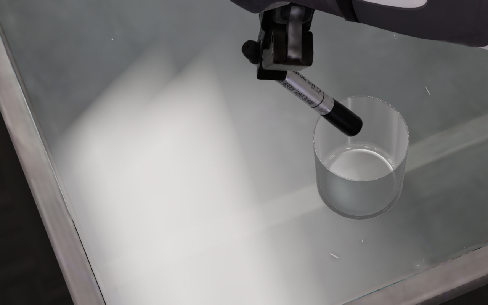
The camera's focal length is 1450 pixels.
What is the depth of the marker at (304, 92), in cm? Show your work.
Physical span ≈ 1.6 cm
Opposite edges: (300, 99), (312, 82)
Apparent span = √((312 - 300)² + (99 - 82)²) = 21 px
Distance = focal length × physical span / apparent span = 1450 × 1.6 / 21 = 110.5 cm
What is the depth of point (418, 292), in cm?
124.4
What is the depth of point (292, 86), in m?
1.086
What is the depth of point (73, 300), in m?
1.260
